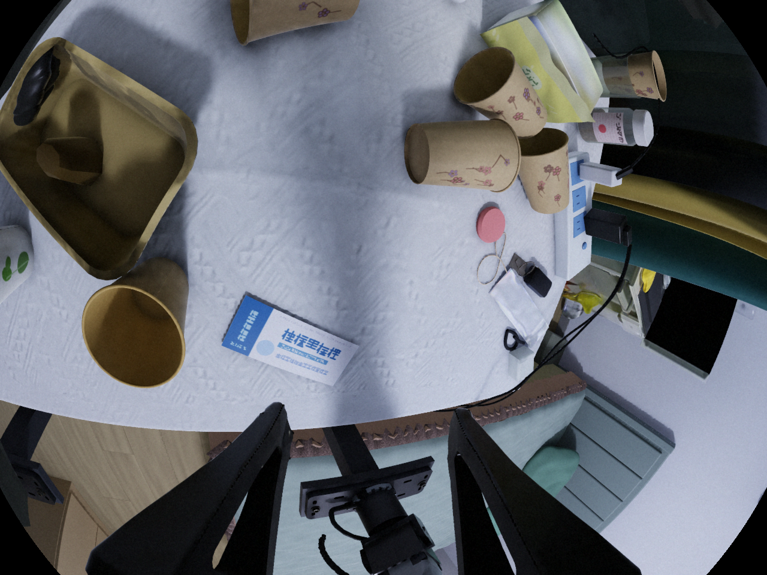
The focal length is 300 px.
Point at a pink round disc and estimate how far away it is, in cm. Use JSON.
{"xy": [490, 221], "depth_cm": 30.4}
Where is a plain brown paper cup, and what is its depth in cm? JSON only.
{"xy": [153, 308], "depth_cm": 19.1}
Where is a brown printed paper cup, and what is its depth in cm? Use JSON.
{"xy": [515, 95], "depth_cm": 20.3}
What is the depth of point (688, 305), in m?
0.93
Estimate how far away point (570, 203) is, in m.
0.33
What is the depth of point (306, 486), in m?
0.32
